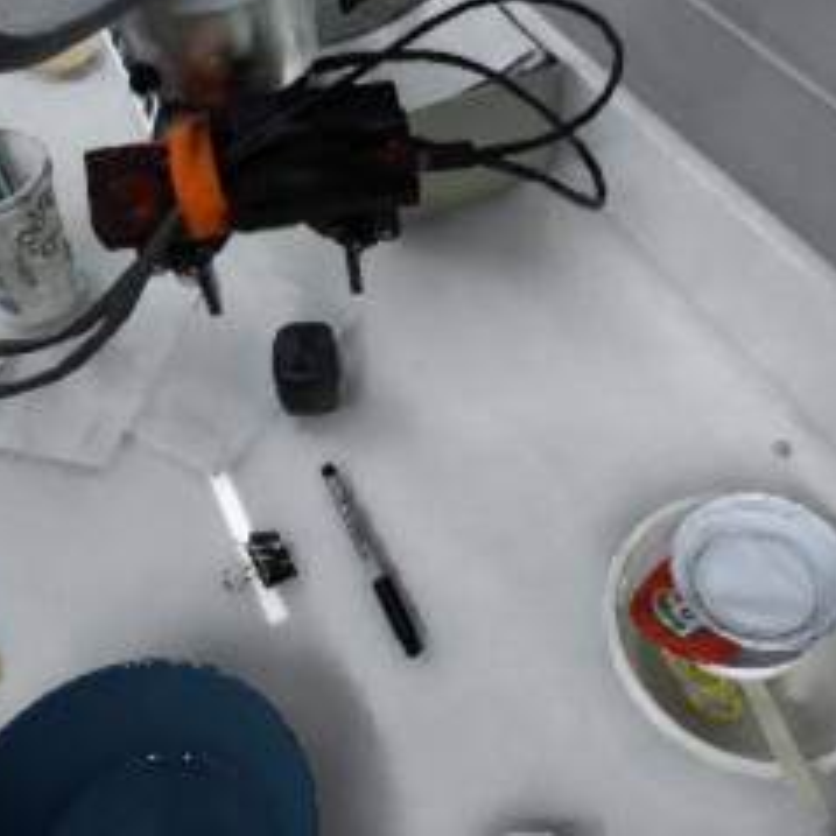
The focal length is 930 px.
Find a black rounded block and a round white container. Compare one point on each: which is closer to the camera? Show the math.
Black rounded block: pixel (299, 351), depth: about 61.0 cm
Round white container: pixel (792, 585), depth: about 50.1 cm
Depths: 50.1 < 61.0
Answer: round white container
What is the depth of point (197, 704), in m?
0.475
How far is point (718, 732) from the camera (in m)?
0.503
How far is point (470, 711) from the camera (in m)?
0.514
